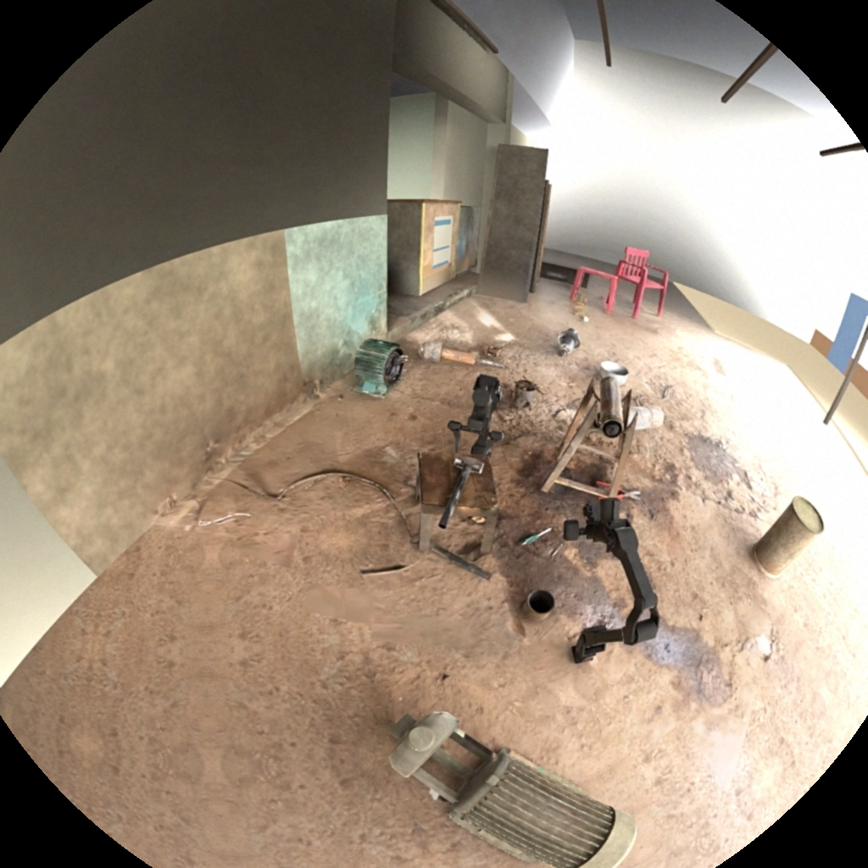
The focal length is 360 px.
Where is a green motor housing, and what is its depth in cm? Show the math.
Pixel: (387, 362)
Edge pixels: (374, 396), (385, 340)
Span in the image = √((385 − 374)² + (396 − 340)²) = 57 px
True span ≈ 33.0 cm
Distance from the camera = focal length × true span ÷ span in the image = 360 × 33.0 ÷ 57 = 208.4 cm
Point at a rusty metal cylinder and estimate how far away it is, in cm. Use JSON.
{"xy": [609, 400], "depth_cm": 133.4}
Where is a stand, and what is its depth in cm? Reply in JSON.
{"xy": [563, 457], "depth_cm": 141.8}
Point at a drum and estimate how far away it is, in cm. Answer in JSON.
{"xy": [783, 542], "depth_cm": 99.7}
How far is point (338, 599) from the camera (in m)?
1.094
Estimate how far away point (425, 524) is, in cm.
118.5
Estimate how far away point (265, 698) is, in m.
0.780
